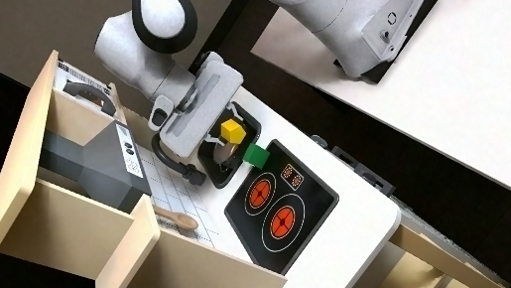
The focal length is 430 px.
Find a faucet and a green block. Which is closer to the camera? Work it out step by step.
Faucet: at (166, 161), depth ≈ 99.4 cm
Green block: at (256, 152), depth ≈ 84.8 cm
Comparison: 84.8 < 99.4
Closer: green block
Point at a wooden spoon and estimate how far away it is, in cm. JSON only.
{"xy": [188, 221], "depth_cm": 77.5}
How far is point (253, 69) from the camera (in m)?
2.479
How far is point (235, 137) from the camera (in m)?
0.851
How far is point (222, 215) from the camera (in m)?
0.911
